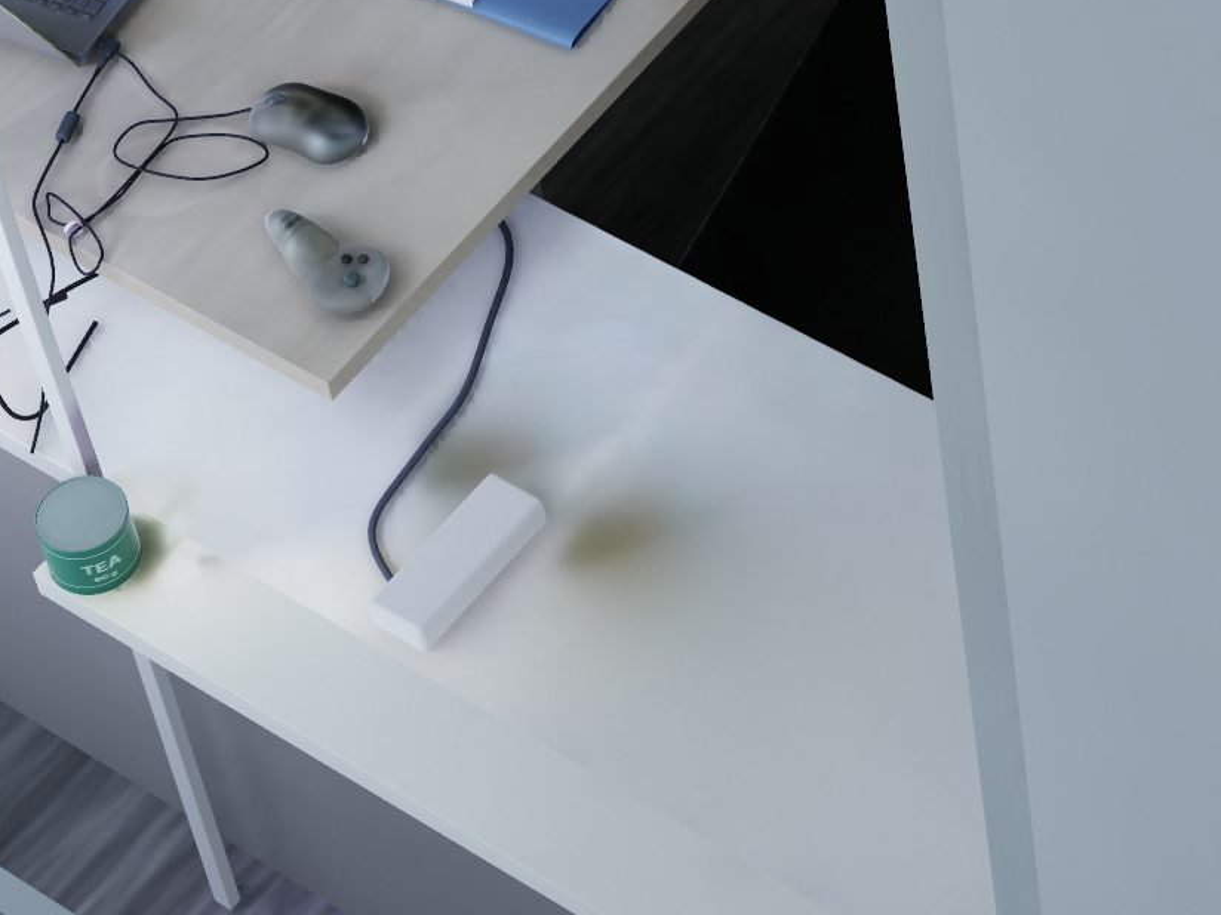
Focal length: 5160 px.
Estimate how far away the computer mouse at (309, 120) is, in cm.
478.1
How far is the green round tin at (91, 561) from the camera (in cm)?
440.0
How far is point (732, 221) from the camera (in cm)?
504.9
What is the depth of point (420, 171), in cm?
458.5
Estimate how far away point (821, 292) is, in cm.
497.5
